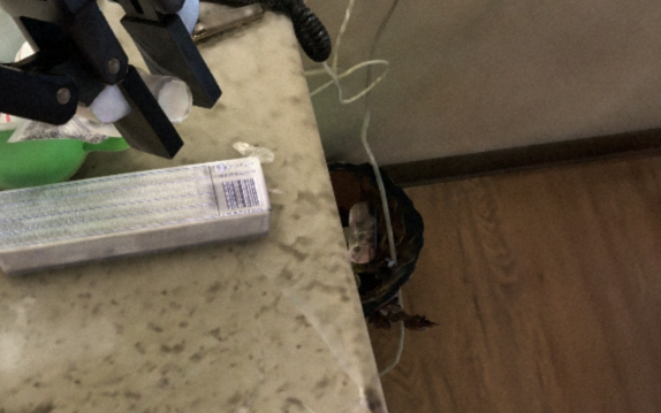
Which sits closer to the camera, the long white box @ [20, 214] or the metal nail clipper @ [233, 18], in this frame? Tell me briefly.

I'd say the long white box.

Which sits closer to the camera, pixel [365, 53] or pixel [428, 406], in this frame? Tell me briefly.

I'd say pixel [365, 53].

What depth does the camera see pixel [261, 215] at, in inches? Roughly is fine. Tell me briefly.

Roughly 17 inches.

